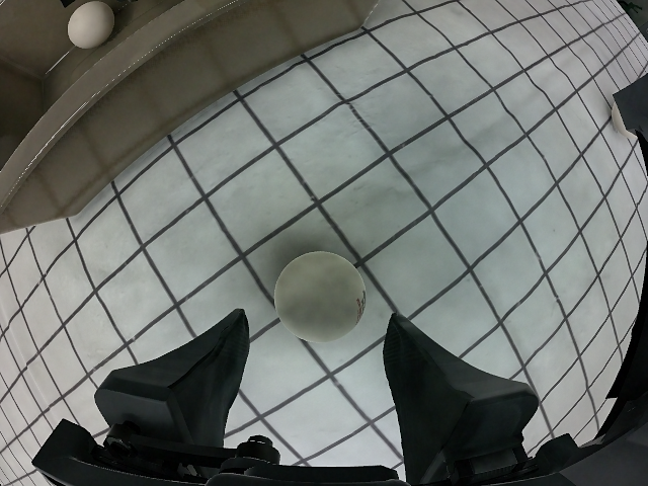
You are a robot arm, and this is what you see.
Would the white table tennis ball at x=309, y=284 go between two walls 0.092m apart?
yes
